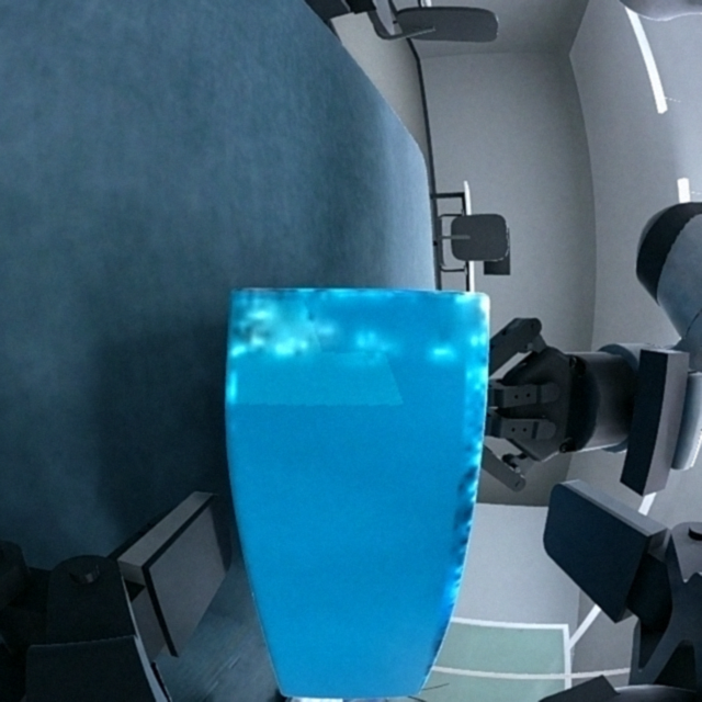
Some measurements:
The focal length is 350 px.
The distance from the camera to the spot at pixel 340,559 is 0.068 metres.
By my estimate, the spot at pixel 122,403 is 0.093 metres from the camera.
Going straight from the spot at pixel 100,192 to the spot at pixel 52,387 covers 0.059 metres.
